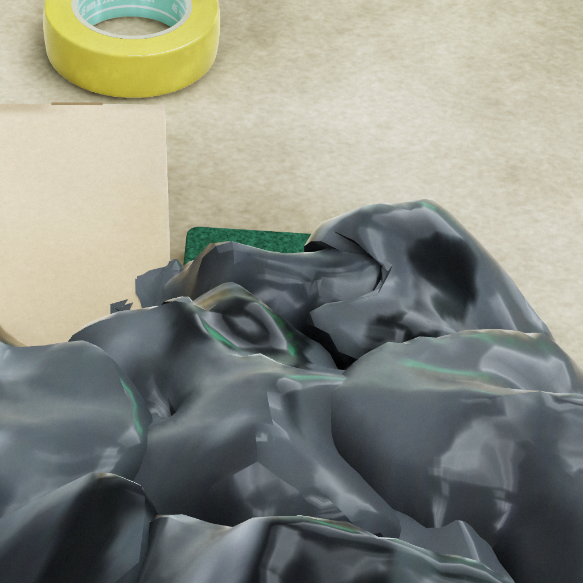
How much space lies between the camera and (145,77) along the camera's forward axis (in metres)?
1.359

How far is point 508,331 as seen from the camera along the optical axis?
106.7 centimetres

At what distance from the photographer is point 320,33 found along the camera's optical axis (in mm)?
1448

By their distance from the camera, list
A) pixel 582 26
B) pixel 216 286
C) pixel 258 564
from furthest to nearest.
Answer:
pixel 582 26, pixel 216 286, pixel 258 564

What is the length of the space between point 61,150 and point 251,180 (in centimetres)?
14.6

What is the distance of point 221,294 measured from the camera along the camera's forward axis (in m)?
1.047

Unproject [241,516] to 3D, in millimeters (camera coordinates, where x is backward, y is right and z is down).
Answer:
(-892, -23, 105)

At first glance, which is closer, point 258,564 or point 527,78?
point 258,564

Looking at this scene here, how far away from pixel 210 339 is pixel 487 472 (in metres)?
0.164

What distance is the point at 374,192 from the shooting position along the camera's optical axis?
1.313 meters

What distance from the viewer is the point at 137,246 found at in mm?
1171

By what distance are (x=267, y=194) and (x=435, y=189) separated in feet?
0.384

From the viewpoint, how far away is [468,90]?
1406 mm

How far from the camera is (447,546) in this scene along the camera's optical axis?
0.911 m

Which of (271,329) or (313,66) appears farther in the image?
(313,66)

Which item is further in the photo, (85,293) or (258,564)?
(85,293)

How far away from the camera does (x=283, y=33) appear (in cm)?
144.6

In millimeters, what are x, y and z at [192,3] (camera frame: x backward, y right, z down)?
(-1398, -72, -210)

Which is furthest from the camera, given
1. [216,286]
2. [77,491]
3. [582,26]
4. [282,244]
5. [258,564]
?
[582,26]

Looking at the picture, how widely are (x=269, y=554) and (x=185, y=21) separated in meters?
0.678

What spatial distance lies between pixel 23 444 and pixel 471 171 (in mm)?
522

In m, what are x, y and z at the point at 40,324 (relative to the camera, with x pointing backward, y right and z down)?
(-1.116, -0.147, 0.019)

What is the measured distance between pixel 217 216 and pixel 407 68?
0.226 m
